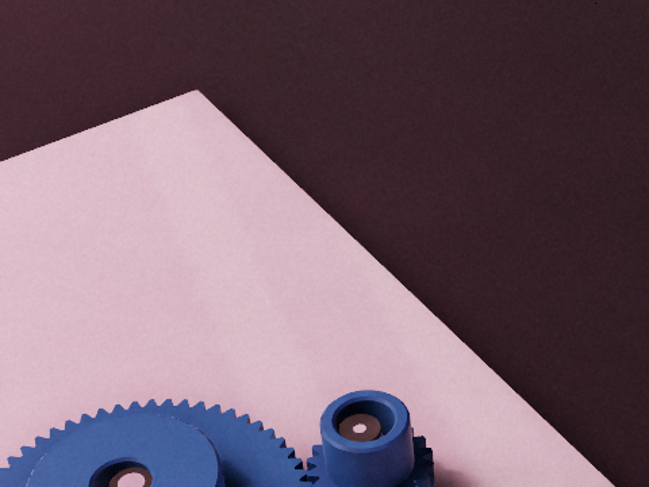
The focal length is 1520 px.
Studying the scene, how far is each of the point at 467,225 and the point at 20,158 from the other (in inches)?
4.47

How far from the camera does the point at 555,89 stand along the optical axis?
38.8 centimetres

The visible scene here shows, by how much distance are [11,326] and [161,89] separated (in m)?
0.108

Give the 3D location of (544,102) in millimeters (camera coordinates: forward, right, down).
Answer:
(383, 55, -36)

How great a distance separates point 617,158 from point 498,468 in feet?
0.367

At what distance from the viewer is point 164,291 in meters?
0.326

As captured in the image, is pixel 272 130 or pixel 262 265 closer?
pixel 262 265

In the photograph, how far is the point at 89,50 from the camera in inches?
17.00

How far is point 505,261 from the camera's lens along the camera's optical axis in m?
0.333

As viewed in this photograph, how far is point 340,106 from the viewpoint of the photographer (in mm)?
393

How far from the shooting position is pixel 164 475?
0.828 ft

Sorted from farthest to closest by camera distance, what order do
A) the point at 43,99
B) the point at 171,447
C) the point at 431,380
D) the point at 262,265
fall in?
the point at 43,99
the point at 262,265
the point at 431,380
the point at 171,447

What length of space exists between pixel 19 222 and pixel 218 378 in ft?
0.259

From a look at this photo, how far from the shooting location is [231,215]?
1.137 feet

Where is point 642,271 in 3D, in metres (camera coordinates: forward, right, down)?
(0.325, 0.068, 0.006)

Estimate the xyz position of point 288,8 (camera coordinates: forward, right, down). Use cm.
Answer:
(43.9, -1.0, -6.8)

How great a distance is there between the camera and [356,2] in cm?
43.8

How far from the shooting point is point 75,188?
0.363 meters

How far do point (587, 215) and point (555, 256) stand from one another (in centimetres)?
1.7

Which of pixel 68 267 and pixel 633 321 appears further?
pixel 68 267

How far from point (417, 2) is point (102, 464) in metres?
0.217

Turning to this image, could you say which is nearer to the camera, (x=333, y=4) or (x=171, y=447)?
(x=171, y=447)

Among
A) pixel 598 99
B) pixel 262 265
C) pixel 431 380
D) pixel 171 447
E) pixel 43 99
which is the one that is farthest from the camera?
pixel 43 99
